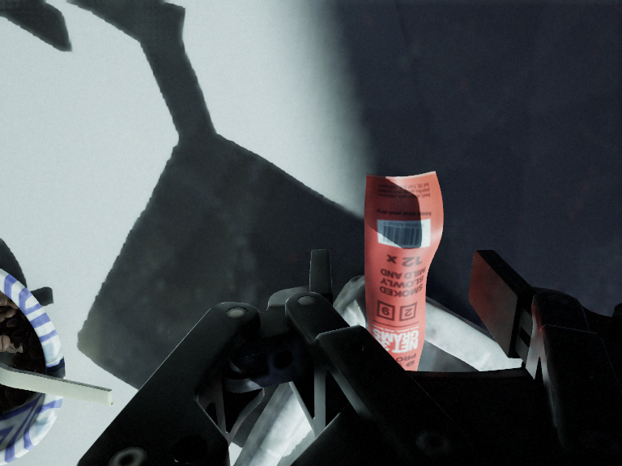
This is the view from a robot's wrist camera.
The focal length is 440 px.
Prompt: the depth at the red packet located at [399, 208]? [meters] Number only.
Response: 0.177

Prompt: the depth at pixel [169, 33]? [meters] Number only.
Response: 0.279

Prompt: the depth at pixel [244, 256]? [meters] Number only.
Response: 0.300

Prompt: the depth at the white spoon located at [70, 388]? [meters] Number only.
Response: 0.269

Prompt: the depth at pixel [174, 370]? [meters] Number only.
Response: 0.092

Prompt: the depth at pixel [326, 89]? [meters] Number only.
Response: 0.282

